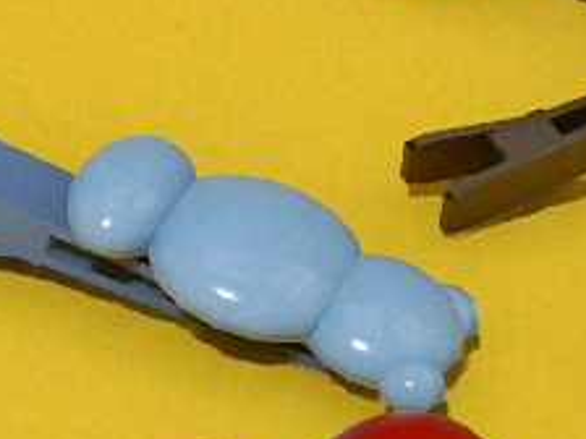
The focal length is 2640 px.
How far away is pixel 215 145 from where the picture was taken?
10.71 inches

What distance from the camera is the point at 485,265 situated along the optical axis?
0.259 m

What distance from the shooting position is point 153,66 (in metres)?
0.285

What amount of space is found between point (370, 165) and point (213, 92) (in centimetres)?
2.0

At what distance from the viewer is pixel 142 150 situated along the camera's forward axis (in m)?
0.240

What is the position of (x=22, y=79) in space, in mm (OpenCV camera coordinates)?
(-28, -15, 278)

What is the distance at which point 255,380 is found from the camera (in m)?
0.237

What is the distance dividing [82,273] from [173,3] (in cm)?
6.3

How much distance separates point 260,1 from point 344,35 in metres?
0.011

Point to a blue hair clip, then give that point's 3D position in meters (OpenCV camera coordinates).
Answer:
(255, 275), at (-0.003, 0.005, 0.232)

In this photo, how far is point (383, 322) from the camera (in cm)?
23.3

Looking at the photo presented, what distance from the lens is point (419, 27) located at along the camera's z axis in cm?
30.1

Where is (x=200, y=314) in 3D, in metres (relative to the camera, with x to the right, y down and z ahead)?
(-0.008, 0.008, 0.232)

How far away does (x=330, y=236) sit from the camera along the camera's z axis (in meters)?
0.239
